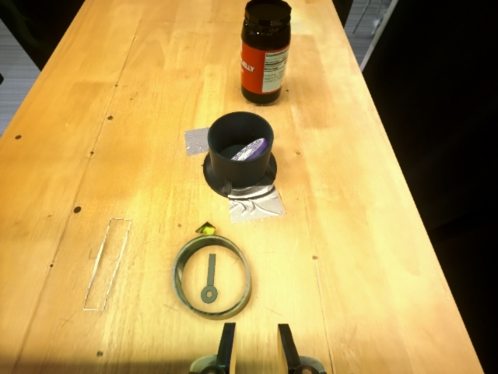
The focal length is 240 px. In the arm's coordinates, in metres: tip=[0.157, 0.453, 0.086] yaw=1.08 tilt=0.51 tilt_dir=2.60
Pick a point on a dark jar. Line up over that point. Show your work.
Dark jar: at (257, 66)
Spot straight below the gripper: (250, 330)
Offset right in the image ≈ 0.009 m
Offset up in the image ≈ 0.325 m
Image right, in the arm's axes = (cos(yaw), sin(yaw)) = (cos(1.08), sin(1.08)) = (0.471, 0.882)
Image up, in the arm's axes = (-sin(yaw), cos(yaw)) = (-0.882, 0.471)
Move = offset right × image right + offset up × image up = 0.009 × (0.471, 0.882) + 0.325 × (-0.882, 0.471) = (-0.282, 0.161) m
Target = tip + move = (0.157, 0.453) + (-0.282, 0.161) = (-0.125, 0.614) m
Distance to move = √((-0.282)² + 0.161²) = 0.325 m
Lined up already (within 0.02 m)? 0.325 ≥ 0.02, so no
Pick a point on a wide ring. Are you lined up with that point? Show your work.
Wide ring: at (232, 246)
Spot straight below the gripper: (250, 330)
Offset right in the image ≈ -0.021 m
Offset up in the image ≈ 0.081 m
Image right, in the arm's axes = (cos(yaw), sin(yaw)) = (cos(1.08), sin(1.08)) = (0.471, 0.882)
Image up, in the arm's axes = (-sin(yaw), cos(yaw)) = (-0.882, 0.471)
Move = offset right × image right + offset up × image up = -0.021 × (0.471, 0.882) + 0.081 × (-0.882, 0.471) = (-0.081, 0.020) m
Target = tip + move = (0.157, 0.453) + (-0.081, 0.020) = (0.076, 0.473) m
Distance to move = √((-0.081)² + 0.020²) = 0.083 m
Lined up (within 0.02 m)? 0.083 ≥ 0.02, so no
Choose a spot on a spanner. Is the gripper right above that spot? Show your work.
Spanner: at (212, 262)
Spot straight below the gripper: (250, 330)
Offset right in the image ≈ -0.044 m
Offset up in the image ≈ 0.068 m
Image right, in the arm's axes = (cos(yaw), sin(yaw)) = (cos(1.08), sin(1.08)) = (0.471, 0.882)
Image up, in the arm's axes = (-sin(yaw), cos(yaw)) = (-0.882, 0.471)
Move = offset right × image right + offset up × image up = -0.044 × (0.471, 0.882) + 0.068 × (-0.882, 0.471) = (-0.081, -0.007) m
Target = tip + move = (0.157, 0.453) + (-0.081, -0.007) = (0.076, 0.446) m
Distance to move = √((-0.081)² + (-0.007)²) = 0.081 m
Lined up (within 0.02 m)? 0.081 ≥ 0.02, so no
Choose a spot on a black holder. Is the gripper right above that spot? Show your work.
Black holder: at (254, 185)
Spot straight below the gripper: (250, 330)
Offset right in the image ≈ 0.006 m
Offset up in the image ≈ 0.165 m
Image right, in the arm's axes = (cos(yaw), sin(yaw)) = (cos(1.08), sin(1.08)) = (0.471, 0.882)
Image up, in the arm's axes = (-sin(yaw), cos(yaw)) = (-0.882, 0.471)
Move = offset right × image right + offset up × image up = 0.006 × (0.471, 0.882) + 0.165 × (-0.882, 0.471) = (-0.143, 0.083) m
Target = tip + move = (0.157, 0.453) + (-0.143, 0.083) = (0.014, 0.536) m
Distance to move = √((-0.143)² + 0.083²) = 0.165 m
Lined up (within 0.02 m)? 0.165 ≥ 0.02, so no
